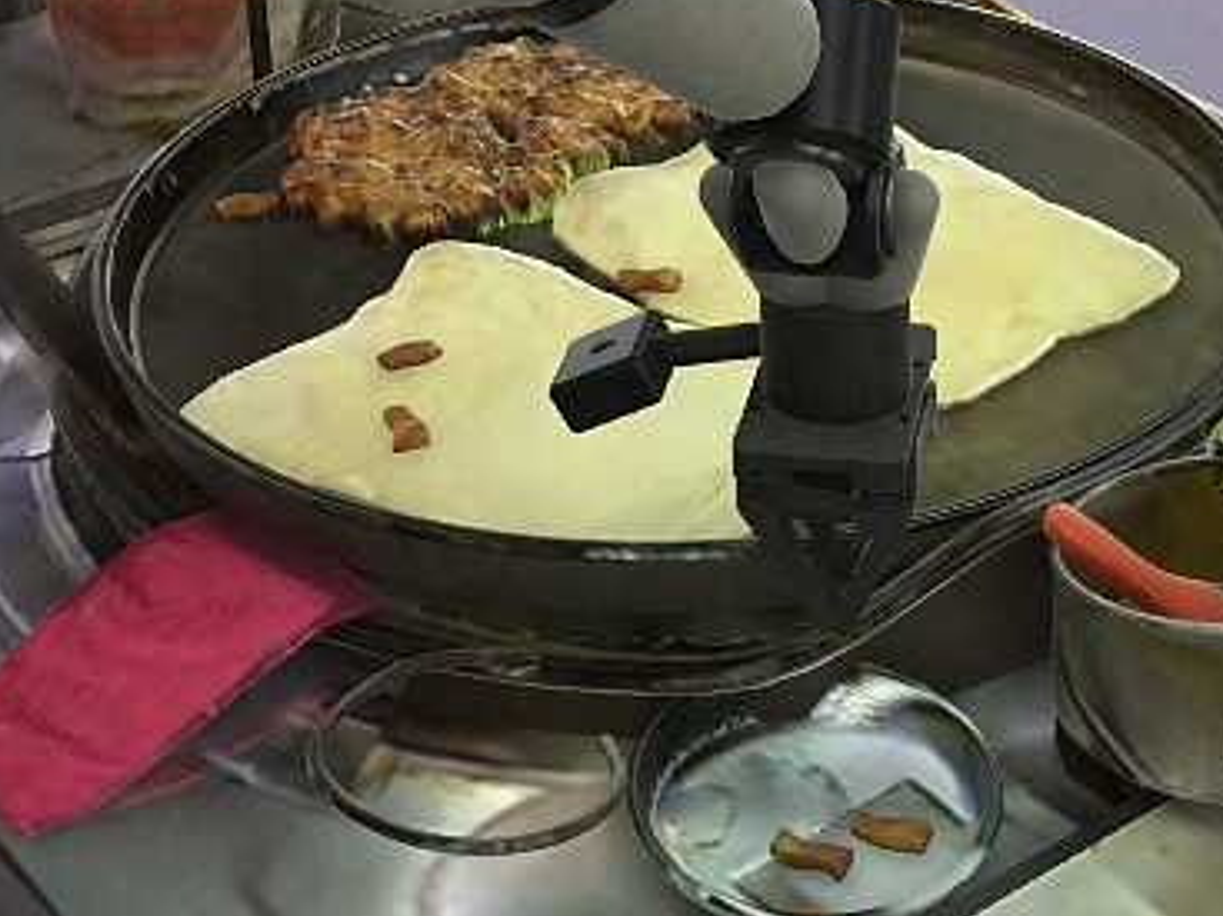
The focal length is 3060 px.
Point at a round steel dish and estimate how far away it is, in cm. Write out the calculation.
Location: (828, 774)
Edge pixels: (640, 837), (999, 773)
Size in the image = √((999 - 640)² + (837 - 773)²) = 365 px
Actual size ≈ 14.9 cm
Depth = focal length · actual size / size in the image = 3060 · 14.9 / 365 = 124.9 cm
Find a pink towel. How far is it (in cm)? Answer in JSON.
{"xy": [134, 651], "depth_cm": 131.3}
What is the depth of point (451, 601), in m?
1.313
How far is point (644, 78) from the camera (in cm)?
97.4
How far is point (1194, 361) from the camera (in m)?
1.431
